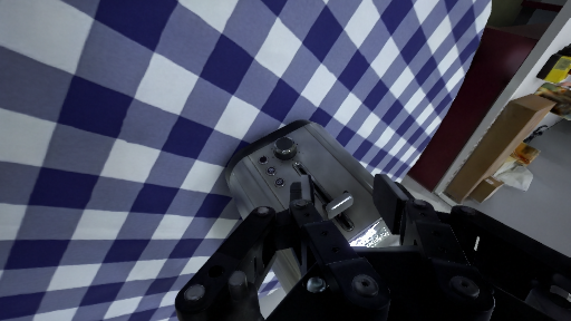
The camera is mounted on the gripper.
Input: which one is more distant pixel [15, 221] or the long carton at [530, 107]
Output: The long carton at [530, 107]
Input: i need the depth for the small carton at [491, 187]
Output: 99.1 cm
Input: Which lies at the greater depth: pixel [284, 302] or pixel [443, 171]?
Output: Pixel [443, 171]
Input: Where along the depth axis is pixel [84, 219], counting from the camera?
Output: 25.0 cm
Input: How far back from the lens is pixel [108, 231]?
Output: 27.5 cm
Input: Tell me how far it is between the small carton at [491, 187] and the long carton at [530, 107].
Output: 35.3 cm
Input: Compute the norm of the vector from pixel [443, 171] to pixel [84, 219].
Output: 121.9 cm
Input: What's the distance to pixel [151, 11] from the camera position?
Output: 18.1 cm
